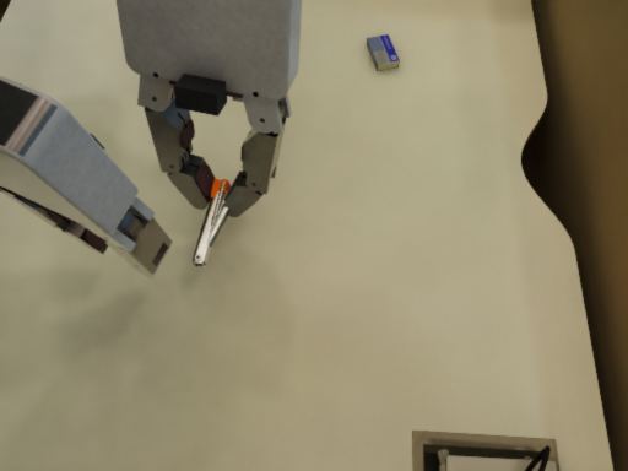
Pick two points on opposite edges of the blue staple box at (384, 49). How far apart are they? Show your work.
True span ≈ 3.5 cm
Edge pixels: (370, 55), (393, 46)
Span in pixels = √((393 - 370)² + (55 - 46)²) = 25 px
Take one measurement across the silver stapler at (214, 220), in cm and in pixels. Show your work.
True span ≈ 9.9 cm
Edge pixels: (202, 266), (226, 179)
Span in pixels = √((226 - 202)² + (266 - 179)²) = 90 px
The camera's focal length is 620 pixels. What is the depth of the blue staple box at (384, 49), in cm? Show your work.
Depth = focal length · true span / span in pixels = 620 · 3.5 / 25 = 86.8 cm
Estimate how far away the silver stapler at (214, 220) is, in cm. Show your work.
Depth = focal length · true span / span in pixels = 620 · 9.9 / 90 = 68.2 cm
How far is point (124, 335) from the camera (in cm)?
67.8
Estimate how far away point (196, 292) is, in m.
0.704
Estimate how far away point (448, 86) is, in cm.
86.6
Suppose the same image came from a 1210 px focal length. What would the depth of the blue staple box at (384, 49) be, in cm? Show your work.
Depth = focal length · true span / span in pixels = 1210 · 3.5 / 25 = 169.4 cm
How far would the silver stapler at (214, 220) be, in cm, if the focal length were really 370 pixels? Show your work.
Depth = focal length · true span / span in pixels = 370 · 9.9 / 90 = 40.7 cm
